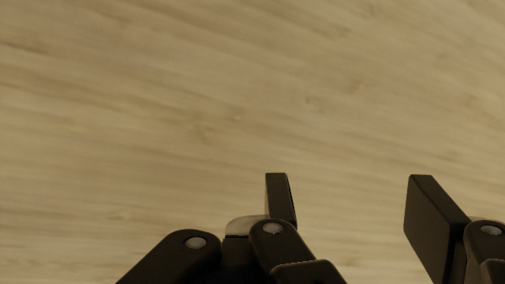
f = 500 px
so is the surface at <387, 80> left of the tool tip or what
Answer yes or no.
no
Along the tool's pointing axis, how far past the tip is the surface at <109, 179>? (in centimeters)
approximately 6.4 centimetres
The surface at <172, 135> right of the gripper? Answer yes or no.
no
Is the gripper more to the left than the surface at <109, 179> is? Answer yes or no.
no
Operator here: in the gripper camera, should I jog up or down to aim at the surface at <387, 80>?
up
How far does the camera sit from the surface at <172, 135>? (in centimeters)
approximately 24.2 centimetres
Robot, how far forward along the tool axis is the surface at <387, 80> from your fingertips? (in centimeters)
approximately 13.5 centimetres
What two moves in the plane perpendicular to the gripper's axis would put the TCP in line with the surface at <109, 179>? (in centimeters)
9.9 centimetres left / 2.0 centimetres down
